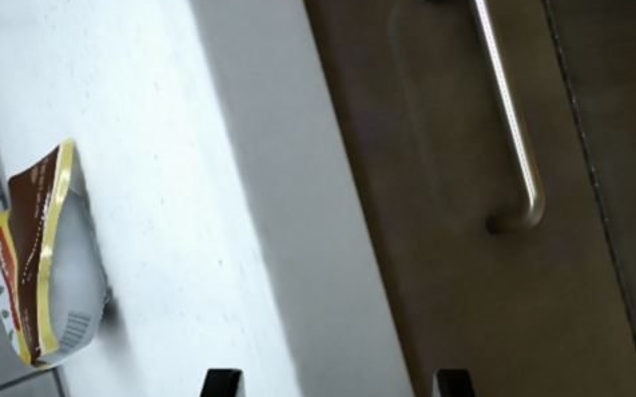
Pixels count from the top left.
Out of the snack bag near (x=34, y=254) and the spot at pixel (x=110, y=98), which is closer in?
The spot at pixel (x=110, y=98) is in front.
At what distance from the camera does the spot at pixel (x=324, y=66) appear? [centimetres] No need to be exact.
It's about 22 centimetres away.
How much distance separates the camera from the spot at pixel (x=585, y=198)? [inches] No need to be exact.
It's about 11 inches away.
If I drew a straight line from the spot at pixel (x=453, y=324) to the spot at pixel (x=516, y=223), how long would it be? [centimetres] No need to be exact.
Roughly 5 centimetres.
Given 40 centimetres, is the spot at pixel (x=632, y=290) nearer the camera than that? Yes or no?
Yes.
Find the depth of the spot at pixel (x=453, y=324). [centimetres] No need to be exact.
I'd say 24 centimetres.
